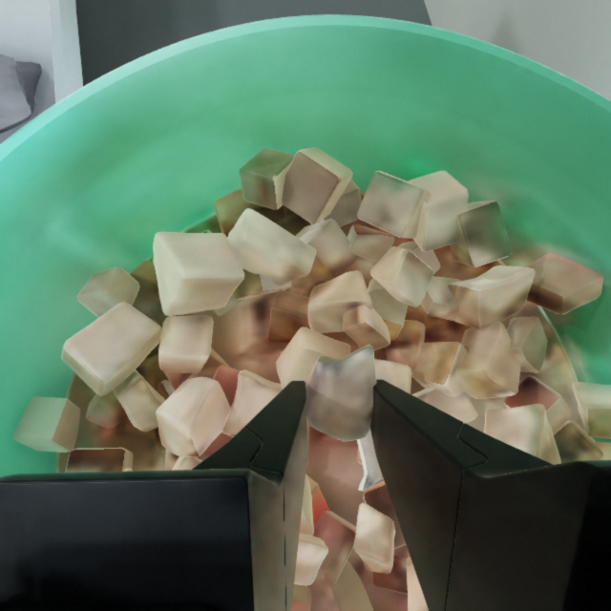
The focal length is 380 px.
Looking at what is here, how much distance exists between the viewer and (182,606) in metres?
0.04

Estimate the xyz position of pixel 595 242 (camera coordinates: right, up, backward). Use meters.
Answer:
(0.123, 0.027, -0.162)

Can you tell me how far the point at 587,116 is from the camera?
132 mm

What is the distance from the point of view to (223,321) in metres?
0.18

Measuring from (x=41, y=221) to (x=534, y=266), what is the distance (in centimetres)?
20.9

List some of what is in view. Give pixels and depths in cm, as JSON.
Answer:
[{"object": "small beige food scrap", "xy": [352, 401], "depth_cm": 10.1}, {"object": "beige block", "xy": [559, 281], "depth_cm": 16.9}]

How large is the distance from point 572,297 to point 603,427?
57mm

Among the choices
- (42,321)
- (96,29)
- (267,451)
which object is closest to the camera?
(267,451)

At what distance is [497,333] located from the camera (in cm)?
15.8

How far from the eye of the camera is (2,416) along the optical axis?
0.475 ft

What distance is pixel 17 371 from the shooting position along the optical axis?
5.92 inches

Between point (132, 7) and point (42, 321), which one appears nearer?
point (42, 321)

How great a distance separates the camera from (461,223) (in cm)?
15.6

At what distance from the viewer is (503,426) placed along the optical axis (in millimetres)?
139

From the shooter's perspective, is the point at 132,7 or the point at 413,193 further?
the point at 132,7

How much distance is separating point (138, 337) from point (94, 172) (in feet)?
0.21

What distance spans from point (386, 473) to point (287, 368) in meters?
0.06

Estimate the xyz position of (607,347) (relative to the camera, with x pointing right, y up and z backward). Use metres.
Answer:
(0.141, -0.019, -0.177)
